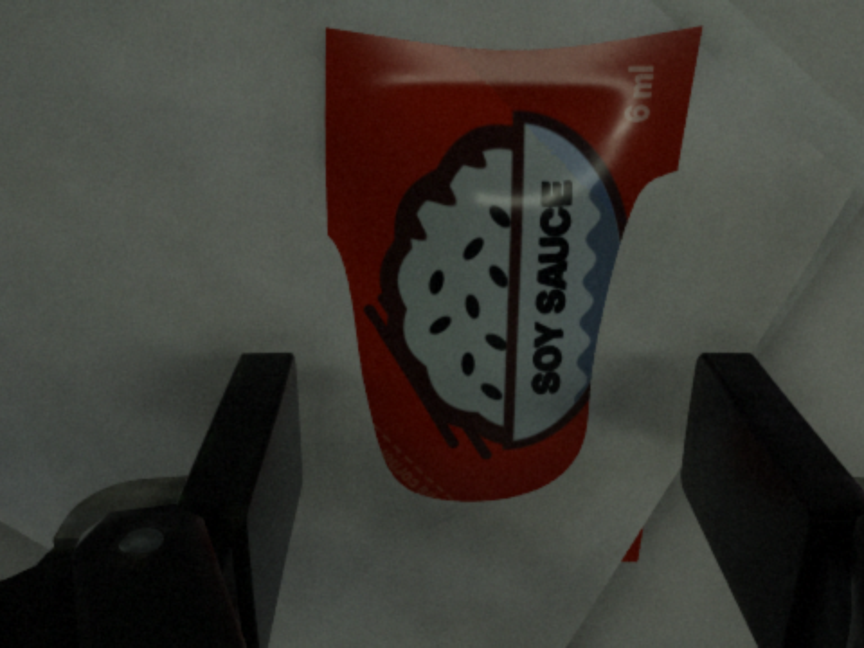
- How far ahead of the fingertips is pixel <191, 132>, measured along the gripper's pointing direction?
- 0.3 inches
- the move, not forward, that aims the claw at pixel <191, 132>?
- 1.6 inches left / 1.4 inches up
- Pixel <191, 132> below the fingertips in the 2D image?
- no
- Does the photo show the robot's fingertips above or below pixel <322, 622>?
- above
